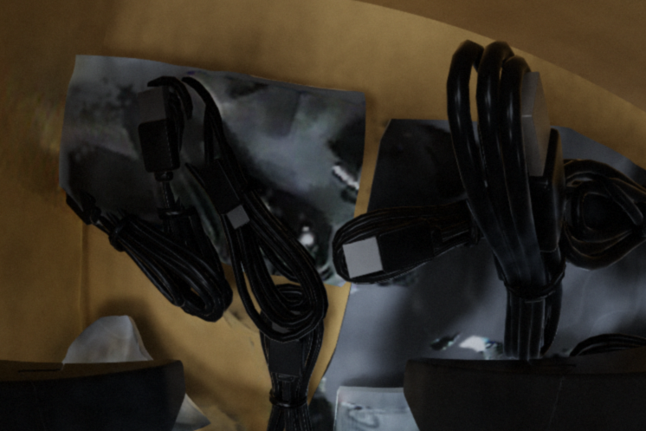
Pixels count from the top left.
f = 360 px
Q: hand lined up w/ the spot at pixel [283, 259] to within 14 millimeters? Return JSON.
A: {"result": false}
Q: What's the straight-line gap from fingertip to the spot at pixel [51, 165] (mm)? Return JSON.
A: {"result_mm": 123}
Q: What's the tool-frame vertical offset between the gripper's line and the cable hank @ [258, 225] (mm)? Return JSON. Use signs: + is down.
A: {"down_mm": -36}
Q: from the fingertips, is the spot at pixel [197, 244] under 100 millimeters away
Return JSON.
A: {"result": true}
Q: What is the distance between the camera and the cable hank @ [258, 225] (mm)? Return JSON.
A: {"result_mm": 120}
Q: What's the along-axis gap between the gripper tips and the spot at pixel [283, 259] (mm)? Return JSON.
A: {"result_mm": 36}
